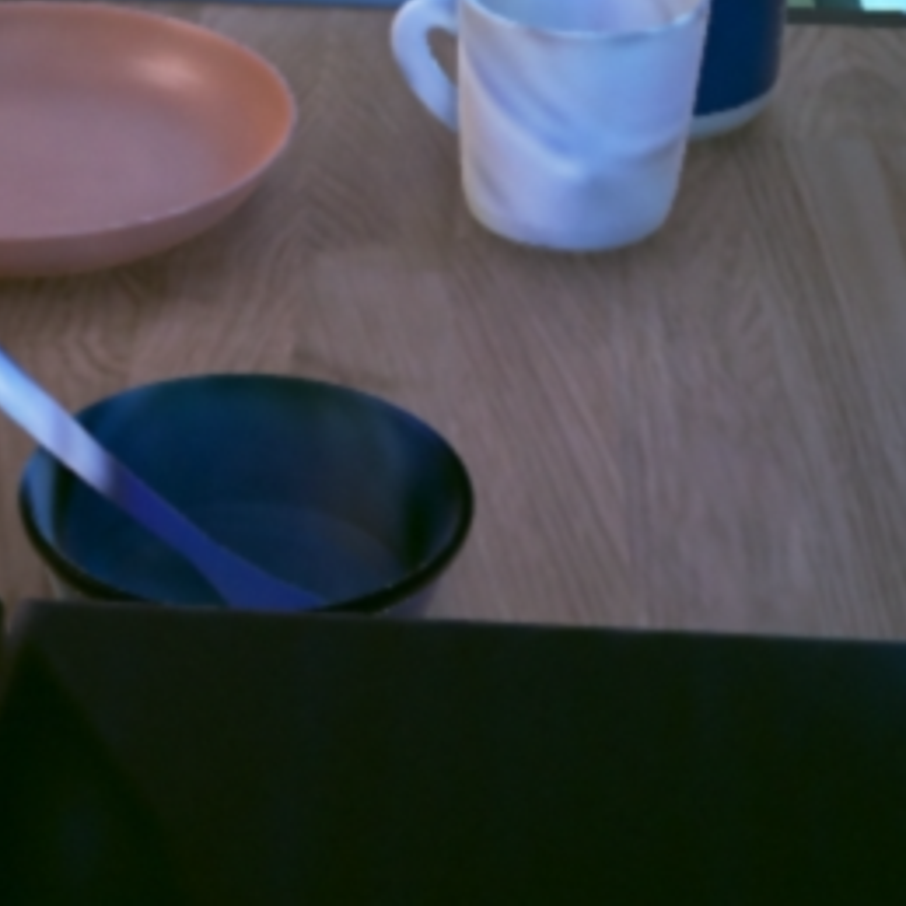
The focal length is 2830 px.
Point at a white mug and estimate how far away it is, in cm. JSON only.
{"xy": [599, 26], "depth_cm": 98.4}
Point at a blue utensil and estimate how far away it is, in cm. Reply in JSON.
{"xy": [33, 411], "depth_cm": 77.1}
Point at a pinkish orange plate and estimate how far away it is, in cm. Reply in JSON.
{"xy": [22, 124], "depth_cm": 104.1}
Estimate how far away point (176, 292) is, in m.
0.939
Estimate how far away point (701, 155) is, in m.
1.020
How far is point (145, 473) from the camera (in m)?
0.800
